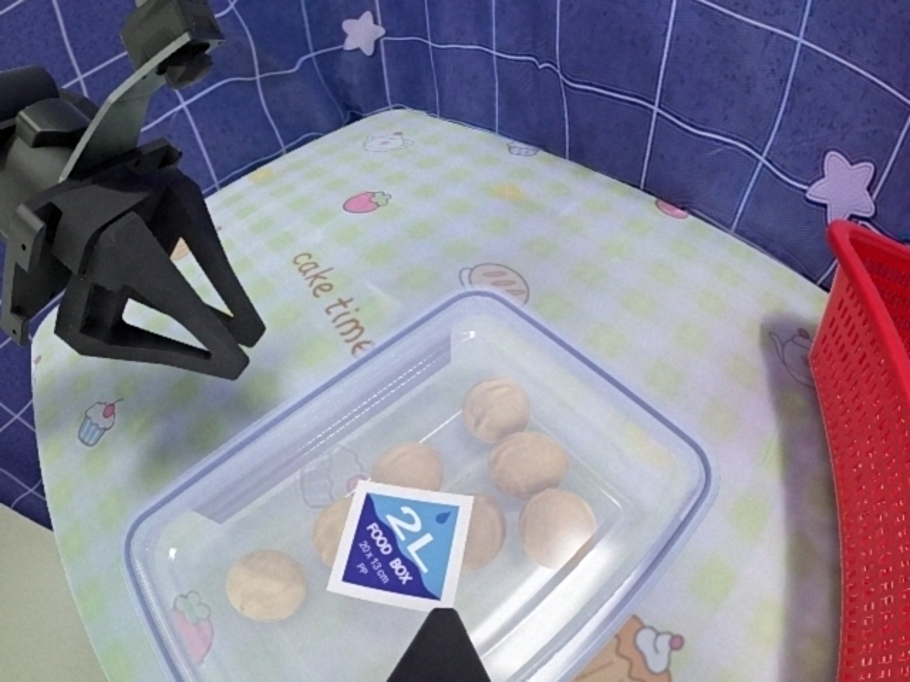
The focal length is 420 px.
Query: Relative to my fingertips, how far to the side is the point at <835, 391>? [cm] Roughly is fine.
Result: 25 right
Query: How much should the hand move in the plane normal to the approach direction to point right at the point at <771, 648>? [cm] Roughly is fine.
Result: 17 right, then 11 down
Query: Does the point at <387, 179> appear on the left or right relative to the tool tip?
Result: left
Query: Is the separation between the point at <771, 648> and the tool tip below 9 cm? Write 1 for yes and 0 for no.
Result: 0
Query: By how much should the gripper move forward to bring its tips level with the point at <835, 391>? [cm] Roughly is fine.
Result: 12
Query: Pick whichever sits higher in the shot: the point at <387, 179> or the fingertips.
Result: the point at <387, 179>
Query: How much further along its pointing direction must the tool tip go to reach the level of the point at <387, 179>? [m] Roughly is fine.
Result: 0.38
